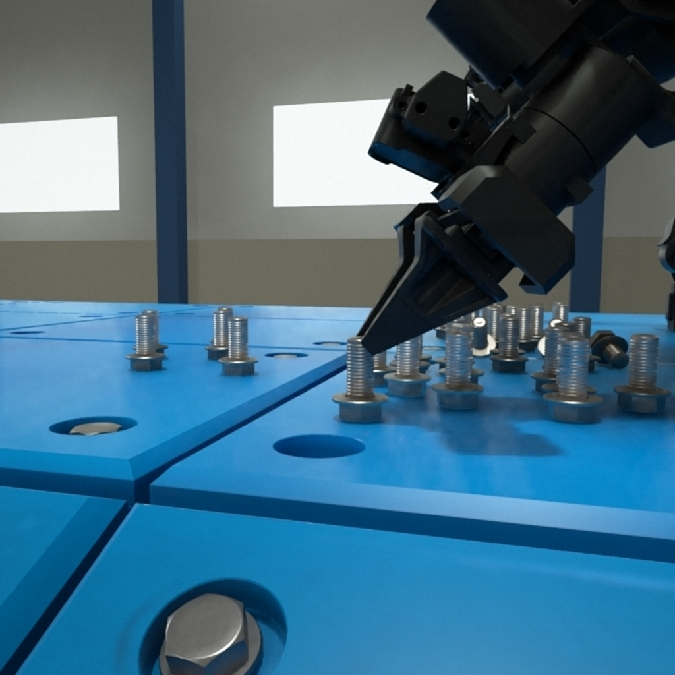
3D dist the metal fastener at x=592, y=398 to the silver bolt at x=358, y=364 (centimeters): 14
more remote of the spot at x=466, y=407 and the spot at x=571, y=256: spot at x=466, y=407
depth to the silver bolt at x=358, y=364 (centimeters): 37
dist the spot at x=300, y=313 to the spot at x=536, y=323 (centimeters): 67
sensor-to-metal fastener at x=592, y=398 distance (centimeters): 38
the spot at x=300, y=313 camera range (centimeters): 136
